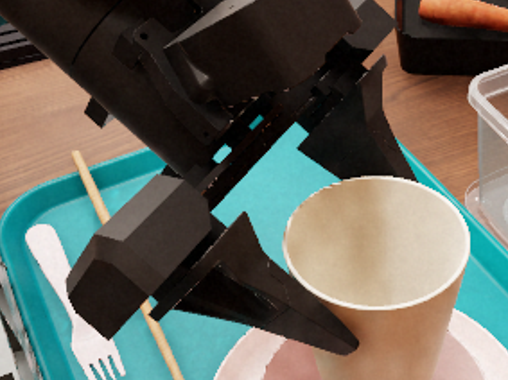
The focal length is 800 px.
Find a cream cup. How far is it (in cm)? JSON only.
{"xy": [410, 246], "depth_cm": 36.9}
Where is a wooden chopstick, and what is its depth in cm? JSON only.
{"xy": [153, 323], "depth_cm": 50.6}
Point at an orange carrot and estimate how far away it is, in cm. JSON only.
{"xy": [451, 4], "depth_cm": 75.6}
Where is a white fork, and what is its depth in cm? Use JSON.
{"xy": [45, 253], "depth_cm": 55.6}
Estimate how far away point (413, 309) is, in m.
0.301
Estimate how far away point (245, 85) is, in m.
0.275
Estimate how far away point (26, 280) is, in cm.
53.7
